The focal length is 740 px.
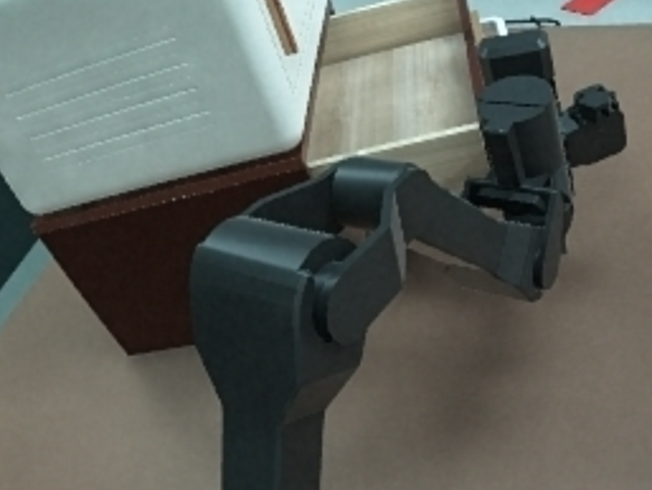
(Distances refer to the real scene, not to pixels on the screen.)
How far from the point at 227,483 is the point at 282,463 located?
40 mm

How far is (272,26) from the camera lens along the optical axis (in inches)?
23.76

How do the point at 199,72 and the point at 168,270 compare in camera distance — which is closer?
the point at 199,72

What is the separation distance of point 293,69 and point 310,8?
14.3 centimetres

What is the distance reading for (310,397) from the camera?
1.078 feet

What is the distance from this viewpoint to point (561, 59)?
992mm

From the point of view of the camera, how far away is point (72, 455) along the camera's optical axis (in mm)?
765

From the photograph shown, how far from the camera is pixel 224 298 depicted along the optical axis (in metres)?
0.327

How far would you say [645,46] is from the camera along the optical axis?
3.110ft

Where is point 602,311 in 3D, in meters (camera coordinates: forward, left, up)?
(0.660, -0.259, -0.066)

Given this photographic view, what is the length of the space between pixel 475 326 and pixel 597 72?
0.455 m

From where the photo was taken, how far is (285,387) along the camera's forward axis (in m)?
0.316

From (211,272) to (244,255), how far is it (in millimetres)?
20

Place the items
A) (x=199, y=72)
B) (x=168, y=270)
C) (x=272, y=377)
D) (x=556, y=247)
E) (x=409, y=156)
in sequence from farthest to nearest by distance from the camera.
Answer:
(x=168, y=270), (x=409, y=156), (x=199, y=72), (x=556, y=247), (x=272, y=377)

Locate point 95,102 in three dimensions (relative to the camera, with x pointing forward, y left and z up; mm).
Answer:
(614, 204, 117)

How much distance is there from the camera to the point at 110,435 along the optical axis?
768mm

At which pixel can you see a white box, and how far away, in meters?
(206, 64), 0.582 meters

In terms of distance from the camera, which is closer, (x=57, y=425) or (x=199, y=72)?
(x=199, y=72)
